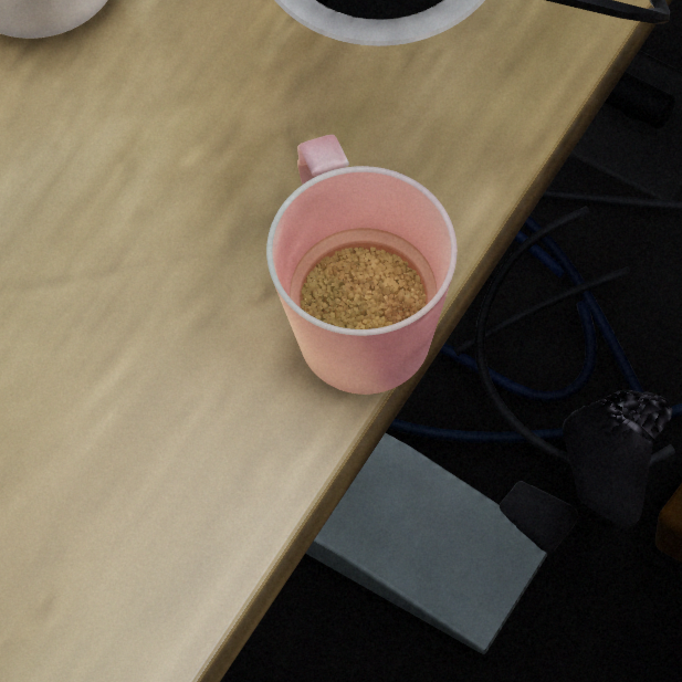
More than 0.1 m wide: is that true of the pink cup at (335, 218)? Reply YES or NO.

NO

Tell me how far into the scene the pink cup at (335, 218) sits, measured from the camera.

about 1.2 m

